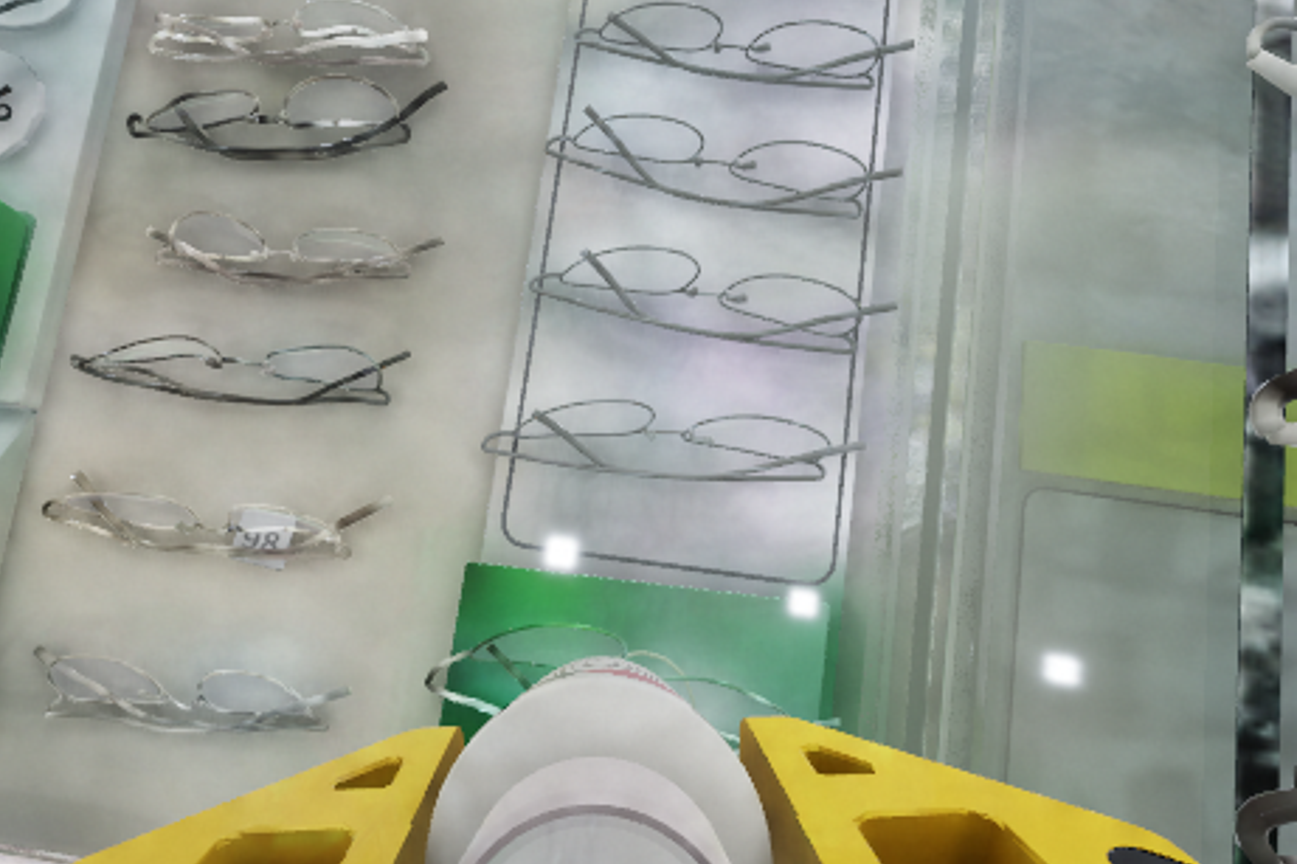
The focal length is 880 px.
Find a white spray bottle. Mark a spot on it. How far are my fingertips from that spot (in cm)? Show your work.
Where the fingertips would meet: at (596, 759), depth ≈ 9.3 cm
White spray bottle: at (552, 735), depth ≈ 6.8 cm
Forward = object depth - fingertip depth = 6.8 - 9.3 = -2.5 cm
Right of the fingertips ≈ -0.4 cm
Down from the fingertips ≈ -1.1 cm
Straight-line distance = sqrt(forward^2 + right^2 + down^2) = sqrt((-2.5)^2 + (-0.4)^2 + (-1.1)^2) = 2.8 cm
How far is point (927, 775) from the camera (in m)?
0.074
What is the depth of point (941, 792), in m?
0.072
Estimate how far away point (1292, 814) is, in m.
0.125
